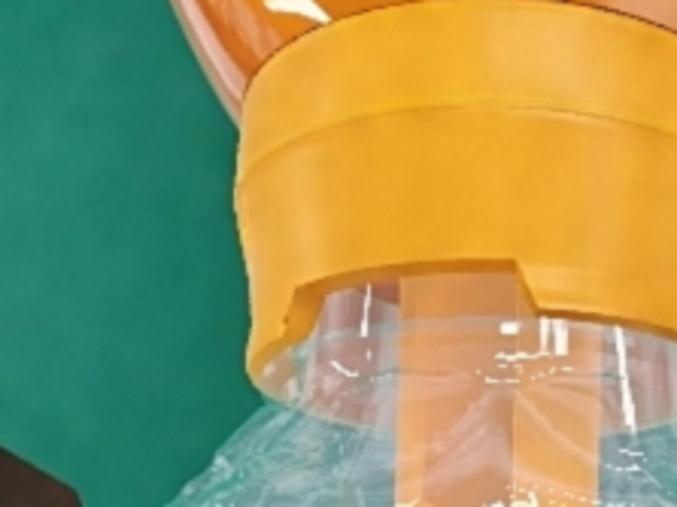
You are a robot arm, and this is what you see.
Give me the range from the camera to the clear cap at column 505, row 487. 84mm
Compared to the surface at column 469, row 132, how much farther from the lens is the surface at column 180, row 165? 99mm
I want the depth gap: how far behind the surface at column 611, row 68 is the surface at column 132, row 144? 105mm
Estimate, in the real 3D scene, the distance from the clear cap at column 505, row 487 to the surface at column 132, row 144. 134mm
